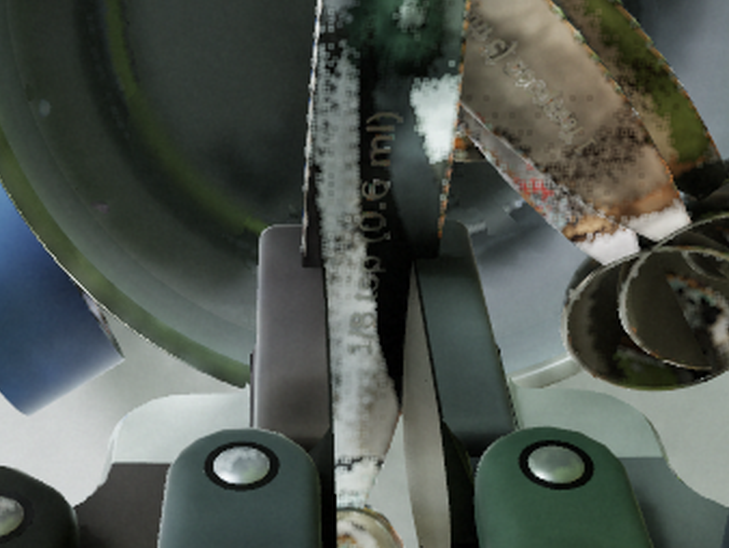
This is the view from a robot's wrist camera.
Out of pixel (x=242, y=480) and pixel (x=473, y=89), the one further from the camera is pixel (x=473, y=89).
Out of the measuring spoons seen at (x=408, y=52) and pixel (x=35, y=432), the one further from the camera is pixel (x=35, y=432).
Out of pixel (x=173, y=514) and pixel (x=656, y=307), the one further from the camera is pixel (x=656, y=307).
